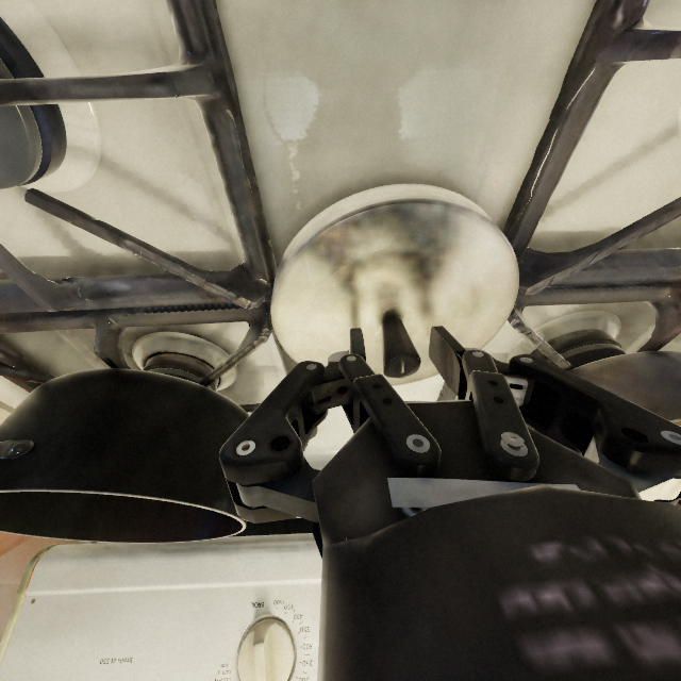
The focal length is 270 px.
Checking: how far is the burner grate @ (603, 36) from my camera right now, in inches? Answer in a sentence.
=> In this image, the depth of the burner grate @ (603, 36) is roughly 3.9 inches.
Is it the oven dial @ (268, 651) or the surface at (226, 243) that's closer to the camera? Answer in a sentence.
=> Depth-wise, of the oven dial @ (268, 651) and the surface at (226, 243), the nearer is the surface at (226, 243).
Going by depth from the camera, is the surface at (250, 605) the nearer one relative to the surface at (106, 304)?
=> no
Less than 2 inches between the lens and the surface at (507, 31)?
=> no
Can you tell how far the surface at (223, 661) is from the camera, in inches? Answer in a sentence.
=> In this image, the depth of the surface at (223, 661) is roughly 9.6 inches.
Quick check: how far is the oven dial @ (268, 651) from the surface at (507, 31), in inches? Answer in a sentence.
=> The vector from the oven dial @ (268, 651) to the surface at (507, 31) has a length of 17.1 inches.
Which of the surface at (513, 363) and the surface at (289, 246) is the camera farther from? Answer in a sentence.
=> Comparing how far the surface at (513, 363) and the surface at (289, 246) are from the camera, the farther is the surface at (289, 246).
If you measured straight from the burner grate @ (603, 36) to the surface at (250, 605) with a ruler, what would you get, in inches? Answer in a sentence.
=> Measured point to point, the burner grate @ (603, 36) and the surface at (250, 605) are 17.5 inches apart.
